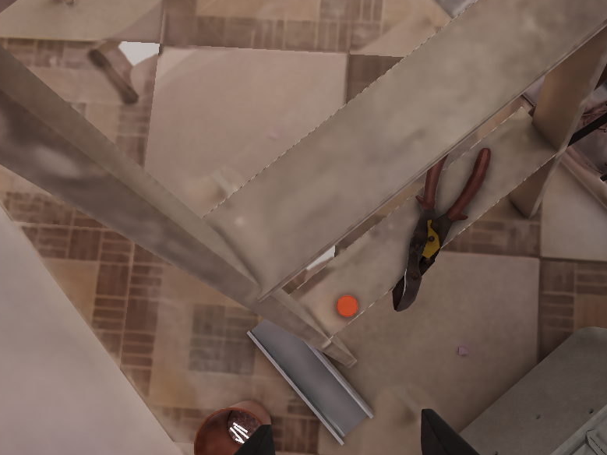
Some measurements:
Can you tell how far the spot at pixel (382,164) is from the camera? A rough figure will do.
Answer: 29 cm.
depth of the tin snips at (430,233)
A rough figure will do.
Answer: 47 cm.
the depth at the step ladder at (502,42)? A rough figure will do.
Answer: 30 cm.
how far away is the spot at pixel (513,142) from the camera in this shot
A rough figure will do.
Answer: 49 cm.
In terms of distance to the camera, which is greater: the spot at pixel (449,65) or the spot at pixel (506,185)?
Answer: The spot at pixel (506,185).
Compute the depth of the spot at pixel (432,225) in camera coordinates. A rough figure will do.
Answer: 47 cm.
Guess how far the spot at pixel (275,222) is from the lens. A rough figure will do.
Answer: 30 cm.
